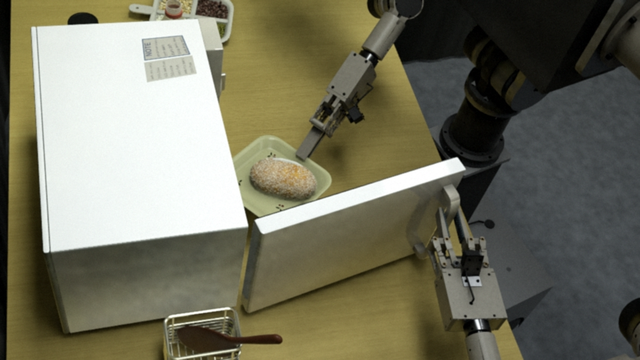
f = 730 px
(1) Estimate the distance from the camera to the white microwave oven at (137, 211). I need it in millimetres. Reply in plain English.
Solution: Maybe 971 millimeters.
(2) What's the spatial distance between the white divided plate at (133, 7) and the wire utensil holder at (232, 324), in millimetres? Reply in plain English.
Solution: Just about 767 millimeters.
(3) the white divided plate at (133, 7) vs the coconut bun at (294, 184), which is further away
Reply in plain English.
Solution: The white divided plate lies farther out.
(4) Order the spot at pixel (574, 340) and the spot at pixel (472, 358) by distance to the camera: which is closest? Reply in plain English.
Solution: The spot at pixel (472, 358).
